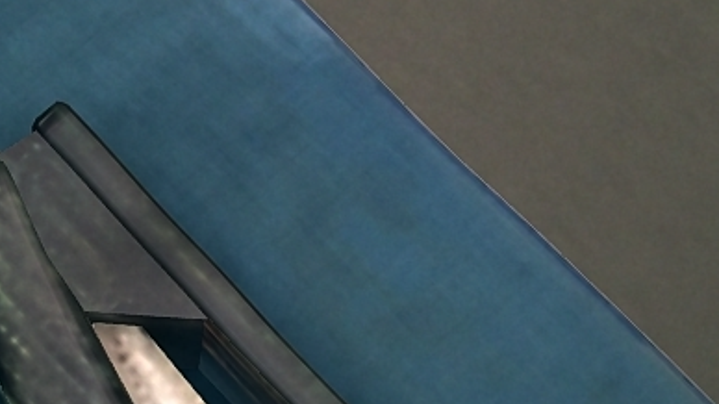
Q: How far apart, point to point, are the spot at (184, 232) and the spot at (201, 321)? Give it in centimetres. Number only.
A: 2
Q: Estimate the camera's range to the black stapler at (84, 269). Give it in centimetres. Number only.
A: 90
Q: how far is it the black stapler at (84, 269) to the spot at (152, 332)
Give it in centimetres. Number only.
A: 2
